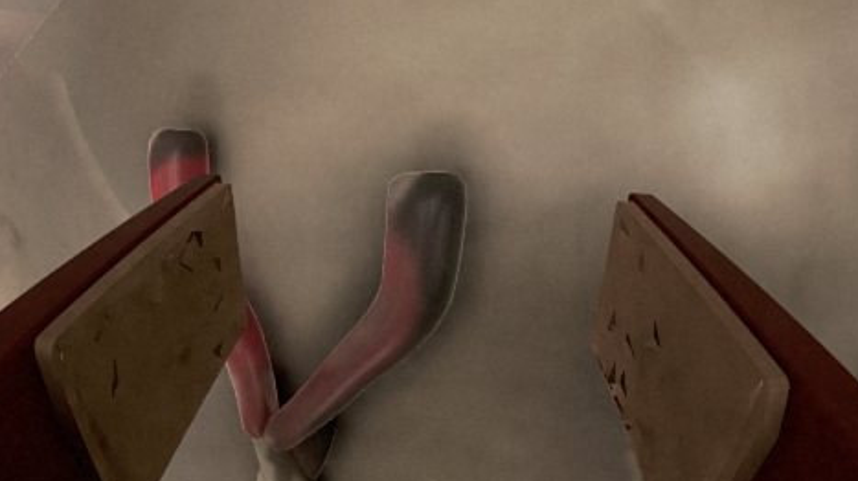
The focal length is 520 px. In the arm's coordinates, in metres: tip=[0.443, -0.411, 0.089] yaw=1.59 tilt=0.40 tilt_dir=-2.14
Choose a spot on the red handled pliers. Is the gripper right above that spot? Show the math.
Red handled pliers: pixel (412, 254)
Spot straight below the gripper: (491, 223)
Offset right in the image ≈ -0.011 m
Offset up in the image ≈ -0.006 m
Image right, in the arm's axes = (cos(yaw), sin(yaw)) = (cos(1.59), sin(1.59)) = (-0.019, 1.000)
Image up, in the arm's axes = (-sin(yaw), cos(yaw)) = (-1.000, -0.019)
Move = offset right × image right + offset up × image up = -0.011 × (-0.019, 1.000) + (-0.006) × (-1.000, -0.019) = (0.006, -0.011) m
Goal = tip + move = (0.443, -0.411) + (0.006, -0.011) = (0.449, -0.422) m
Length of the move = √(0.006² + (-0.011)²) = 0.013 m
Lined up (within 0.02 m)? 0.013 < 0.02, so yes
